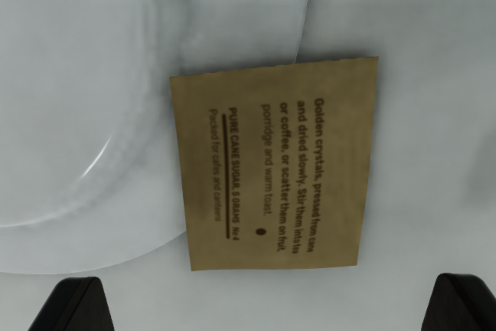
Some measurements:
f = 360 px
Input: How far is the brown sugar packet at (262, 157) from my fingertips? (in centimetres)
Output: 2.9
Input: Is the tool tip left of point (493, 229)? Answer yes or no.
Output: yes
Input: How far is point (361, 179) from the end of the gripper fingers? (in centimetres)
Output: 3.5
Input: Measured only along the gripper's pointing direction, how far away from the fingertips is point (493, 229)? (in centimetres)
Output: 1.8
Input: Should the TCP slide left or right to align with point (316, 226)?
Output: right
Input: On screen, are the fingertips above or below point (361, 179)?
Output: below
